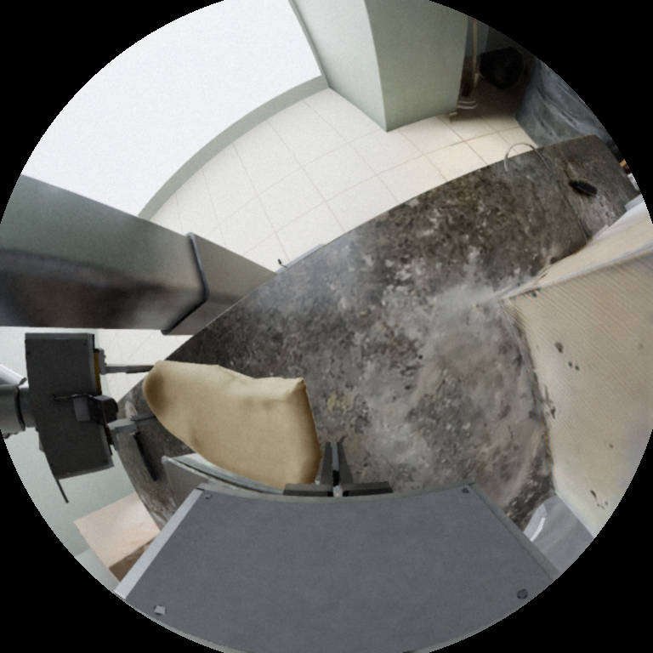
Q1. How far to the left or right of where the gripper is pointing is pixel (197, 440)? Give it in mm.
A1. 135 left

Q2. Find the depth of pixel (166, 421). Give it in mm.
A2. 218

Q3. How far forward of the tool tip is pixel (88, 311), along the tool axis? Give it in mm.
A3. 19

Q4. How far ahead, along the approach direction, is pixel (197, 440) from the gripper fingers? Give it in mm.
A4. 11

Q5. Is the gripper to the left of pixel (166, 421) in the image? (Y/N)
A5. N

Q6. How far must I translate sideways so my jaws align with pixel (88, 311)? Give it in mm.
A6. 326 left

